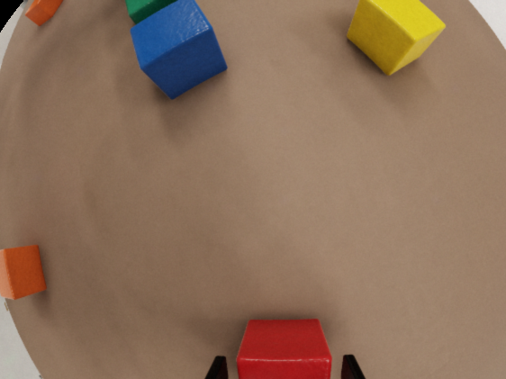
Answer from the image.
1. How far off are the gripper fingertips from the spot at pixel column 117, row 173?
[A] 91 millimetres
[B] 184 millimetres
B
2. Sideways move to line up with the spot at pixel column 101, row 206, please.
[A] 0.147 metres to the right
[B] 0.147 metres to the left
B
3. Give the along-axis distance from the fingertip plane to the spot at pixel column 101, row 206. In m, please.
0.013 metres
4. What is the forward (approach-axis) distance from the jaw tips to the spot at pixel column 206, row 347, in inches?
0.6 inches
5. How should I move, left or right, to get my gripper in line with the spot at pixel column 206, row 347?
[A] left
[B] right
A
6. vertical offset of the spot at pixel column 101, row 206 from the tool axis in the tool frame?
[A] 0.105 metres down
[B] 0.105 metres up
B
